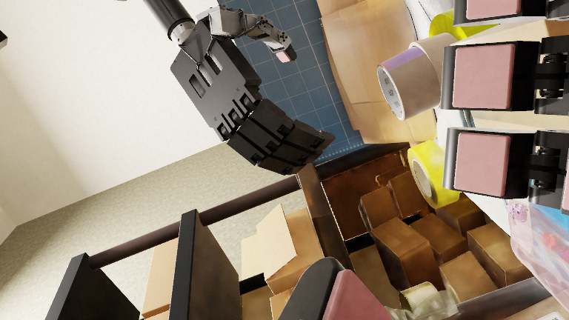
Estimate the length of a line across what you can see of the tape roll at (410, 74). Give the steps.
True size ≈ 8.2 cm
Opposite edges: (397, 54), (422, 112)
Size in pixels = √((422 − 397)² + (112 − 54)²) = 63 px
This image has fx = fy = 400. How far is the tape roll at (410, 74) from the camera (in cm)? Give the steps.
Distance = focal length × true size / size in pixels = 400 × 8.2 / 63 = 52.1 cm
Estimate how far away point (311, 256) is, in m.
0.713
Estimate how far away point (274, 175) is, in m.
1.726
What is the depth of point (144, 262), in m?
1.515
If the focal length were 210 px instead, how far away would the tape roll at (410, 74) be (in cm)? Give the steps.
Distance = focal length × true size / size in pixels = 210 × 8.2 / 63 = 27.3 cm
